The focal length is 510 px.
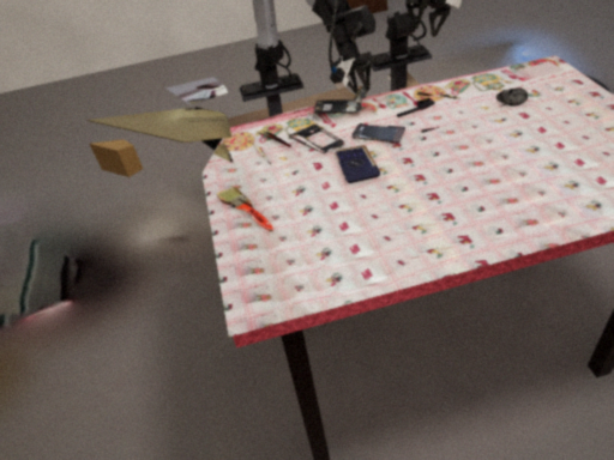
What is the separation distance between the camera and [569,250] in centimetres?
111.7

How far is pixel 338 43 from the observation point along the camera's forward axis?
144.1 cm

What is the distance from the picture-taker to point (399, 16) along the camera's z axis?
1.649 m

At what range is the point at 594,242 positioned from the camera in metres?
1.121

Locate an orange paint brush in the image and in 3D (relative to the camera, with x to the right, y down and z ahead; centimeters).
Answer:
[227,195], at (-20.8, -8.9, 133.4)

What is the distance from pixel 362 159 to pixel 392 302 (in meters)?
0.455

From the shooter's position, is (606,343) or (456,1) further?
(606,343)

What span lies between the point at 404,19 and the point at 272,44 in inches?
17.31

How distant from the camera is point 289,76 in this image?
1723mm

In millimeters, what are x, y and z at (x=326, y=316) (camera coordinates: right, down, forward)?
(41, 181, 1061)

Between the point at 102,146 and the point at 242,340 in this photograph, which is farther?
the point at 102,146

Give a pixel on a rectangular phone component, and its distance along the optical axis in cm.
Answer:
[399,131], 147.0 cm

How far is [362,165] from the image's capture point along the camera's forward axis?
4.457 ft

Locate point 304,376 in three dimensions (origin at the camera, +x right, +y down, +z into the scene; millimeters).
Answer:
(-7, 366, 1271)

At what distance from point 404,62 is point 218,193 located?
84.8 centimetres

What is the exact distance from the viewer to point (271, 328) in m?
1.044

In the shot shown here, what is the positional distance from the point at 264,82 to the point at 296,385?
0.981m

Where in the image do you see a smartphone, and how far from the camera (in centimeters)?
[361,167], 135.5 centimeters

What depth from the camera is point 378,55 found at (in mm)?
1785

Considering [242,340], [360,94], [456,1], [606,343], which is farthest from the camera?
[606,343]
